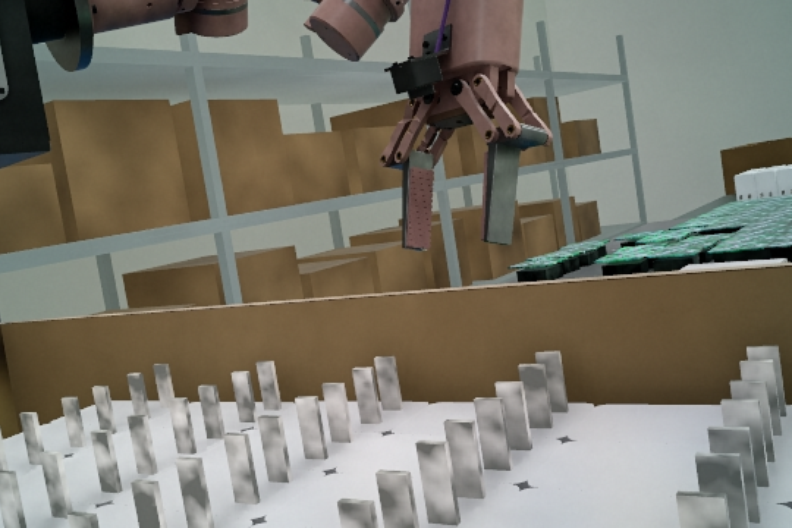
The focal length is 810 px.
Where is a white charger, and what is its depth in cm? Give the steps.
Pixel: (320, 443)
Edges: (296, 397), (344, 461)
Span in the image = √((344 − 296)² + (461 − 397)²) = 80 px
Physical span ≈ 2.0 cm
Distance = focal length × physical span / span in the image = 810 × 2.0 / 80 = 20.2 cm
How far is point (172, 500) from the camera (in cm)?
19.3
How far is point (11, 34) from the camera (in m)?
0.817
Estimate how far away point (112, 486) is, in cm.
20.6
